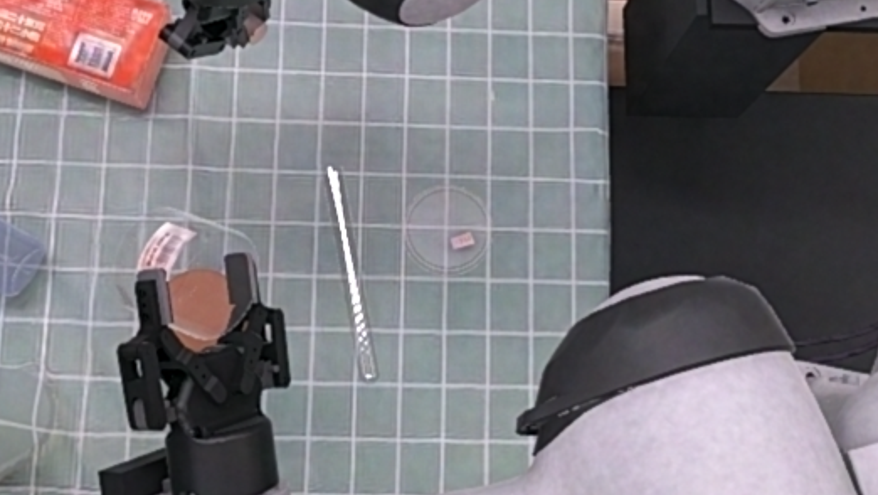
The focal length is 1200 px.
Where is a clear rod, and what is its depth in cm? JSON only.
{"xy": [370, 367], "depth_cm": 103.7}
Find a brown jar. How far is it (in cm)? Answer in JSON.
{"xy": [224, 270], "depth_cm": 82.6}
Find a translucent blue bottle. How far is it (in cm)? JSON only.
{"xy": [5, 250], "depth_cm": 99.7}
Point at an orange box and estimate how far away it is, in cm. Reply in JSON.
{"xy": [96, 26], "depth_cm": 104.2}
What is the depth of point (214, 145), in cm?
108.8
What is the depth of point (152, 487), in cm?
86.0
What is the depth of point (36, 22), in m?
1.04
